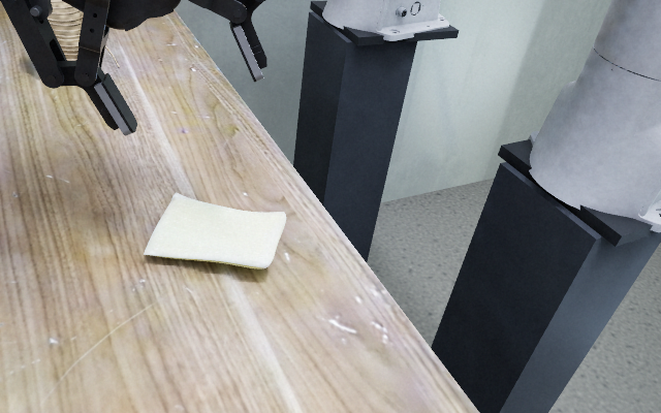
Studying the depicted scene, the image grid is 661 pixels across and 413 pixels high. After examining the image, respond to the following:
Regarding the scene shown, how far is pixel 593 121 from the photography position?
1.727 feet

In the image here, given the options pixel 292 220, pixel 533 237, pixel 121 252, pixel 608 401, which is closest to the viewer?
pixel 121 252

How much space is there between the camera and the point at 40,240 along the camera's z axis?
43.4cm

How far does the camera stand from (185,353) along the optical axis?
367 millimetres

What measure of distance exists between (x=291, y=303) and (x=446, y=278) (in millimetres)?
1392

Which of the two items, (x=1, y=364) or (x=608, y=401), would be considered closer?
(x=1, y=364)

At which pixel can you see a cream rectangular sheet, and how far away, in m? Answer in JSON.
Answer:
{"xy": [191, 232], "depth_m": 0.446}

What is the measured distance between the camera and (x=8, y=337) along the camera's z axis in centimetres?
36.0

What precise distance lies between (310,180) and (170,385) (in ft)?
2.513

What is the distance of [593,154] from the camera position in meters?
0.534

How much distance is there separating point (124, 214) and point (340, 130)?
55.3 cm

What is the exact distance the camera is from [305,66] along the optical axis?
101.2 cm

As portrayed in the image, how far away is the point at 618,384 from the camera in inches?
58.71

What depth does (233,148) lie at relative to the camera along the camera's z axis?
0.576 meters

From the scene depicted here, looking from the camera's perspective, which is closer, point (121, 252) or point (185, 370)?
point (185, 370)

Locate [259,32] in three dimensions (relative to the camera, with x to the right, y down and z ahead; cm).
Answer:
(-18.2, -44.7, 140.0)

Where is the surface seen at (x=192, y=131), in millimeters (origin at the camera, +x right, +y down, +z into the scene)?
(-150, -81, 592)

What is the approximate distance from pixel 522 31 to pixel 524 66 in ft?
0.483
